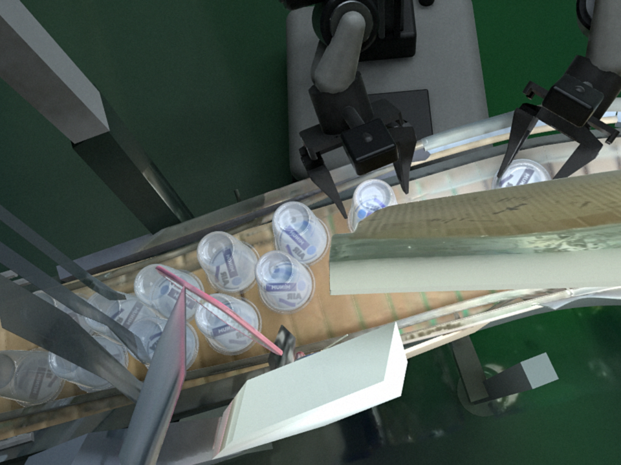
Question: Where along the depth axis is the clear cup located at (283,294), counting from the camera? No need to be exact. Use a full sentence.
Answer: Seen from the camera, the clear cup located at (283,294) lies at a depth of 65 centimeters.

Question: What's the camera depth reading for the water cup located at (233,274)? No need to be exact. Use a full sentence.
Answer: The camera is separated from the water cup located at (233,274) by 67 centimeters.

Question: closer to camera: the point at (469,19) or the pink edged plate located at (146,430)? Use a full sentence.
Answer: Of the point at (469,19) and the pink edged plate located at (146,430), the shallower in depth is the pink edged plate located at (146,430).

